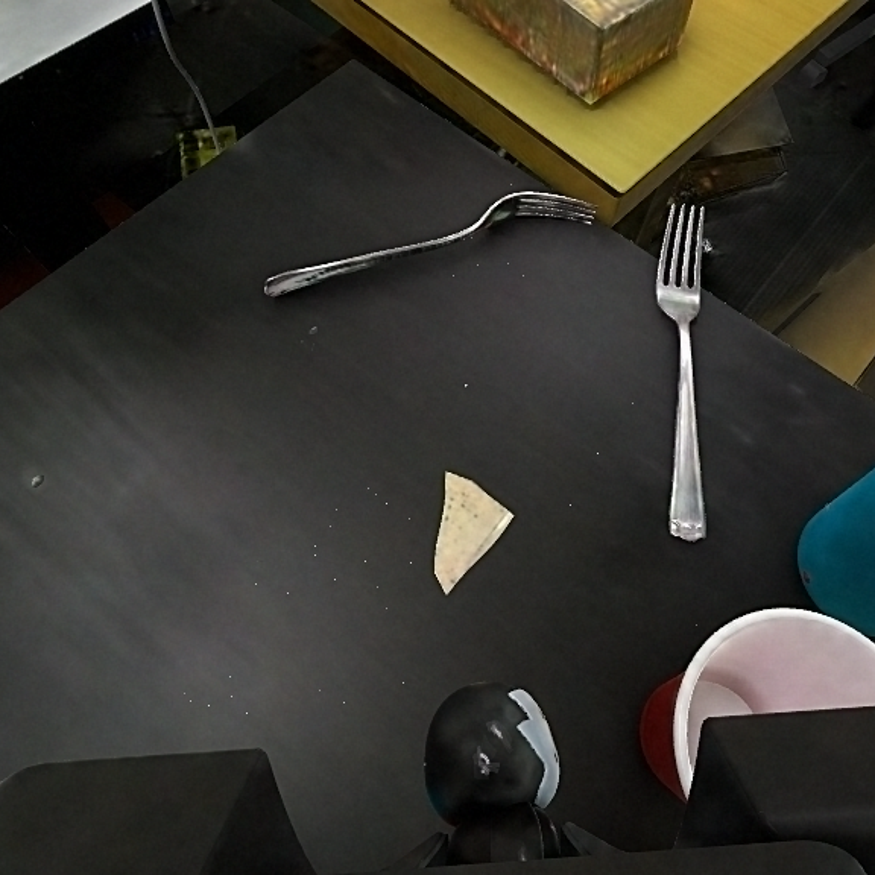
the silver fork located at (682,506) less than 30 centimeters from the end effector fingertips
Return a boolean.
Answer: True
